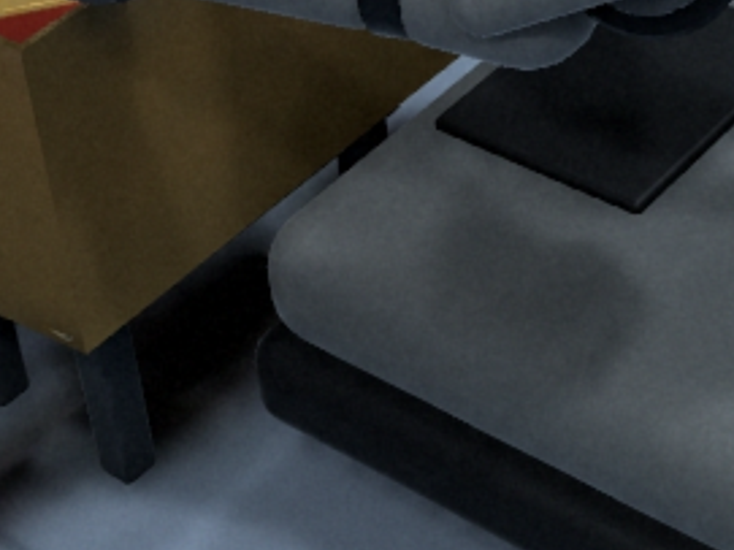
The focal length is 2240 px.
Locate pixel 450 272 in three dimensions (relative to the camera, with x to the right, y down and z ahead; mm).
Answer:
(47, -2, 1247)

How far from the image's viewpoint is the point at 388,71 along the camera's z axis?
4.610 ft

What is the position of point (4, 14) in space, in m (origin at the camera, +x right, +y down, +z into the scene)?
(-0.193, -0.138, 1.195)

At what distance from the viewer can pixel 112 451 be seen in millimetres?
1406

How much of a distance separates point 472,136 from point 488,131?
0.033 ft

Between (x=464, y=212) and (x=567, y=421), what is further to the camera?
(x=464, y=212)

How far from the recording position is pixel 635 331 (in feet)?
3.933

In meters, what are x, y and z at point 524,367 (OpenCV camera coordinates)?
(0.084, 0.049, 1.203)

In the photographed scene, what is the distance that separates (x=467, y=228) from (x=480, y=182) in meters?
0.042

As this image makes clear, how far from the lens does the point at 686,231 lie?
1256 mm

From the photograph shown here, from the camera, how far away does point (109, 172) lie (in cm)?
122.5

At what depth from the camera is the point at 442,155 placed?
1.326 metres

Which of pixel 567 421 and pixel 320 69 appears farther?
pixel 320 69

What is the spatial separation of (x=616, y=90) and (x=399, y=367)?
0.228m

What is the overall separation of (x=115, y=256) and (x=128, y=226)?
0.060ft

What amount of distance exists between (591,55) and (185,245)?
27.9 cm

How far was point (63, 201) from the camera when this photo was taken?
1204 mm

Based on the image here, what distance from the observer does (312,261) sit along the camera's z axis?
1.281 m

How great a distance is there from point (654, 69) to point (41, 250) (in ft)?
1.284

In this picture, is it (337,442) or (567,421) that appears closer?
(567,421)

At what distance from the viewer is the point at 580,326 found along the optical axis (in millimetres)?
1205
